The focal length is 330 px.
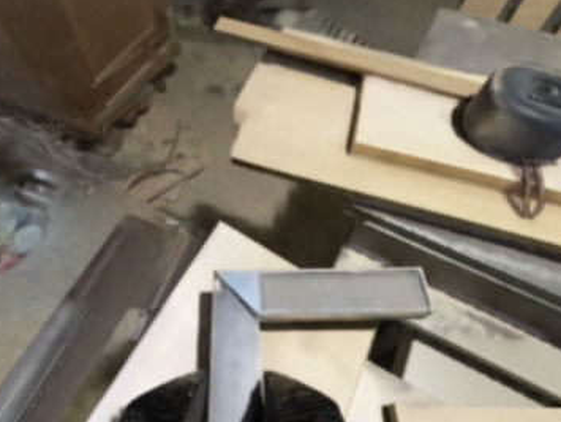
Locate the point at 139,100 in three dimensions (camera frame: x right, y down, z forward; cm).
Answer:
(-74.9, -57.1, 162.5)

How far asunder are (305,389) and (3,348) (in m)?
1.24

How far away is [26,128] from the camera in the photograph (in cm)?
144.5

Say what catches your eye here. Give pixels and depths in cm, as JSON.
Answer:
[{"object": "long light wooden board", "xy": [308, 97], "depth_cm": 37.2}, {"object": "thin wooden lath", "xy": [403, 70], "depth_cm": 36.9}, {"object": "dark tape measure", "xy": [506, 108], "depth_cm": 28.7}]

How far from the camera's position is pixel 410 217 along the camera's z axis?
1.050 ft

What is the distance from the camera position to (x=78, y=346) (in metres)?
0.15

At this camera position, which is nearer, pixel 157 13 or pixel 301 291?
pixel 301 291

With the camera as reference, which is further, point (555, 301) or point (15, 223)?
point (15, 223)

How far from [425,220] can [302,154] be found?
12.7 cm

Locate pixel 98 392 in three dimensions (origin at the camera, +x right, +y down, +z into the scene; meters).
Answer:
(-0.549, 0.539, 0.923)

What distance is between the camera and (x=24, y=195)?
1243mm

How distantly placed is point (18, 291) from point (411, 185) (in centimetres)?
129.3

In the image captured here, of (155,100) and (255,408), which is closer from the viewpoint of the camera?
(255,408)

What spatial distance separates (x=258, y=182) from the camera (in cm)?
141.3

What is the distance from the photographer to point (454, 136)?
0.33m

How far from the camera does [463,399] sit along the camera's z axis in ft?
1.09

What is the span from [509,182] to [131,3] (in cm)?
140.6

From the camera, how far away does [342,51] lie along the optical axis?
380 millimetres
